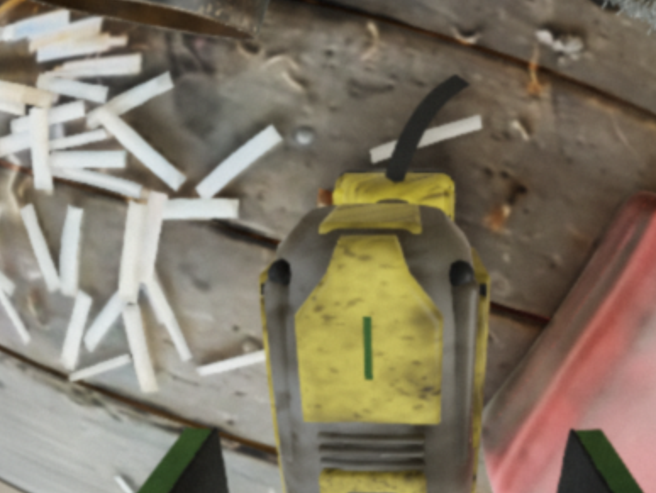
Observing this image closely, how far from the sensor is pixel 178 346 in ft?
1.209

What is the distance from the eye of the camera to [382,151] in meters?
0.318

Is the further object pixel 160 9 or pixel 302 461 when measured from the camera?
pixel 160 9

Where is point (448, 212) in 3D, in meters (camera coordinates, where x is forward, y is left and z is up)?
(0.274, -0.063, 0.018)

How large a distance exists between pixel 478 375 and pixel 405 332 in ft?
0.085

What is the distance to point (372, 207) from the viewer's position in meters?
0.130

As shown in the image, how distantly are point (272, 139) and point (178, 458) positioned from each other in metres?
0.242

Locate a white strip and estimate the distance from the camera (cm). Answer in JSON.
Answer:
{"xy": [4, 88], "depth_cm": 34.6}

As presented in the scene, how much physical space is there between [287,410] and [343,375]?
0.78 inches

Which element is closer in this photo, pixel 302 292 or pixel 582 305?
pixel 302 292

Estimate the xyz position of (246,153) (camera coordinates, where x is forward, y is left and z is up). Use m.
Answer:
(0.332, 0.052, 0.059)

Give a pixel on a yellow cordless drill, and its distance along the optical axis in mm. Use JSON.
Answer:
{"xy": [334, 366], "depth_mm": 107}

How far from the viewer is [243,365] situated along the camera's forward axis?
36.7 cm

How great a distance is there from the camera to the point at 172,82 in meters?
0.329

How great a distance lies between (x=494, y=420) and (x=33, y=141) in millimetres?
377

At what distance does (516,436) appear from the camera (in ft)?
0.904

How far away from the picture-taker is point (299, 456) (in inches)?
4.65

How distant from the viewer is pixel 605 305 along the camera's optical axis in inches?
10.01
